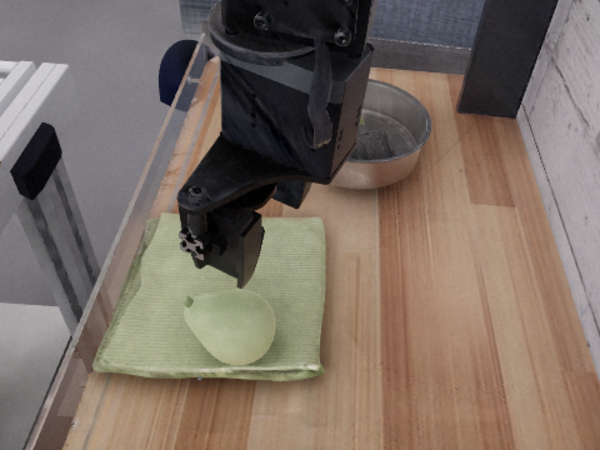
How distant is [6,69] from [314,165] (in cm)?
36.7

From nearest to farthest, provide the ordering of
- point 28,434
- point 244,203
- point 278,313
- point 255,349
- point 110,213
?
point 244,203 → point 255,349 → point 278,313 → point 28,434 → point 110,213

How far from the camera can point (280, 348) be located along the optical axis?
0.28m

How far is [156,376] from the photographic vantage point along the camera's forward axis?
0.27 m

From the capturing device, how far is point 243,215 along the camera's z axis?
0.686ft

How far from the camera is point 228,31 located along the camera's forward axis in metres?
0.18

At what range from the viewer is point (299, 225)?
1.120ft

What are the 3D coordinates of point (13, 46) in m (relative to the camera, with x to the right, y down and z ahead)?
(-0.747, -0.464, 1.525)

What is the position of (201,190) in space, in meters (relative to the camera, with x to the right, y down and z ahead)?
(-0.033, -0.012, 0.193)

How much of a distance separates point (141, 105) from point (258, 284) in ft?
3.77

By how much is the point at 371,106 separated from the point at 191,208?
0.27 metres

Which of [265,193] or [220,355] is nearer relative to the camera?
[265,193]

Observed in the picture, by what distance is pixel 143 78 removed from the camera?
4.735ft

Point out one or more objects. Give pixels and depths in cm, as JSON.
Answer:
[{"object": "light green fruit", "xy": [226, 329], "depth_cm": 25.1}]

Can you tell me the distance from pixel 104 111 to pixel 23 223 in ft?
2.78

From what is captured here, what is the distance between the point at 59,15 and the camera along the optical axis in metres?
1.66

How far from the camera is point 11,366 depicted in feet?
2.15

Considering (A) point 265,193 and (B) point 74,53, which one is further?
(B) point 74,53
